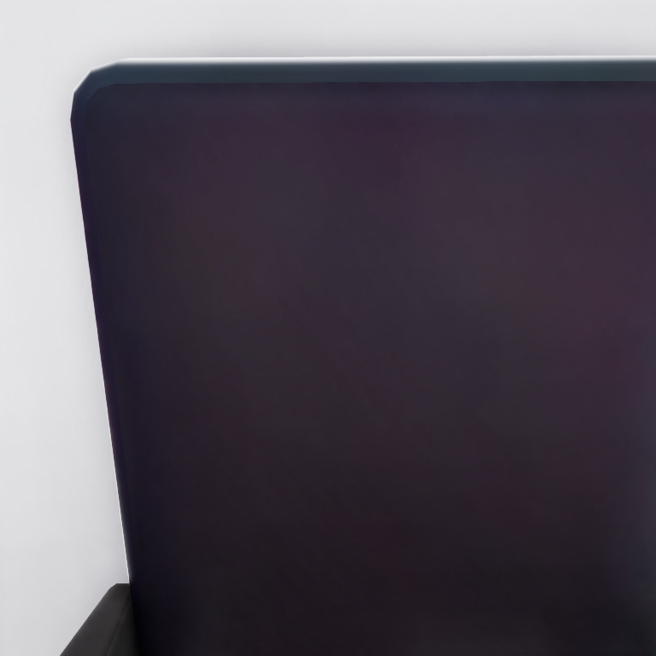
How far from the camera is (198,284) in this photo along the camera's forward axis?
8.0cm

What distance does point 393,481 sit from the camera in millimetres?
90

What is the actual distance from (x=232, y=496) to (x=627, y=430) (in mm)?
47

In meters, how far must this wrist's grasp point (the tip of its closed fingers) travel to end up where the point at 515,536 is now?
0.022

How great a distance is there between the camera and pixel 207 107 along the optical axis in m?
0.074

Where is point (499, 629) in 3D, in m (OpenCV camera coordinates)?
(0.022, 0.039, 0.098)

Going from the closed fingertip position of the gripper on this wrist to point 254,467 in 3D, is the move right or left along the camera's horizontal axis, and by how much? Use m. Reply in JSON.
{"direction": "left", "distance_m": 0.019}

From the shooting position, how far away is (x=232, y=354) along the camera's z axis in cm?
8.3

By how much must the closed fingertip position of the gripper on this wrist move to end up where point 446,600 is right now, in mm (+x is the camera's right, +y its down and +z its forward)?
(4, -4, -8)

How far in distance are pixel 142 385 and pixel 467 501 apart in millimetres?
41

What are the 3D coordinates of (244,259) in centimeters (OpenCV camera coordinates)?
(-0.9, -0.7, 7.9)

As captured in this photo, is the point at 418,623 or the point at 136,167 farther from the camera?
the point at 418,623

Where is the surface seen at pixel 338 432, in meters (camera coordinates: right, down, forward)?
(0.001, 0.012, 0.087)

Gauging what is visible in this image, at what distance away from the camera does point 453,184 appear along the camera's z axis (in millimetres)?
77

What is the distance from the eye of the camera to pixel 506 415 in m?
0.087

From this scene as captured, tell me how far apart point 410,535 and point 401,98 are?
2.02 inches

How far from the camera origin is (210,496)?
0.090 m

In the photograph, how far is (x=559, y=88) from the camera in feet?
0.240

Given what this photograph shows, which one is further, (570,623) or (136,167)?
(570,623)

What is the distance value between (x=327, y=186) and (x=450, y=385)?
2.6 cm

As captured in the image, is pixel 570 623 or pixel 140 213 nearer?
pixel 140 213

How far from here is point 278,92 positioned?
0.240ft
